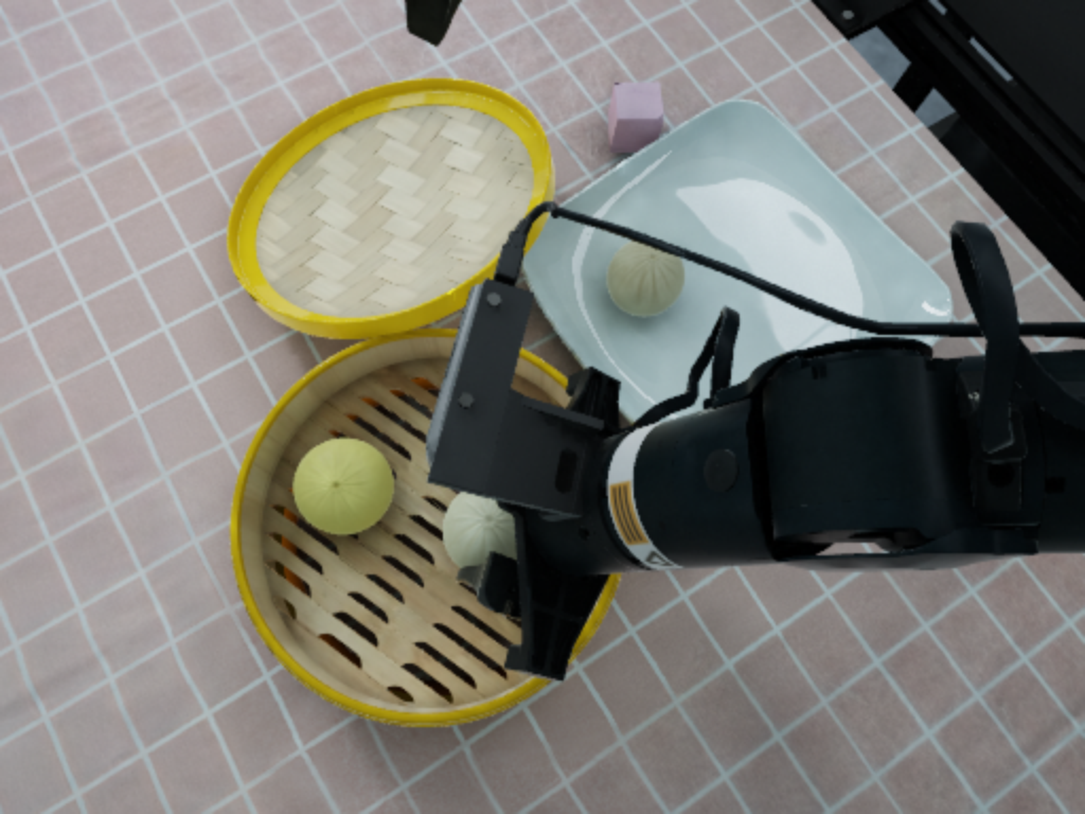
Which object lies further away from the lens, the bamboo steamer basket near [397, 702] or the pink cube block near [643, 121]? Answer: the pink cube block
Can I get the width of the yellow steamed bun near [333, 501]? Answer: 56 millimeters
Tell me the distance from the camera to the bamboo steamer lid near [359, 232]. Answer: 500 millimeters
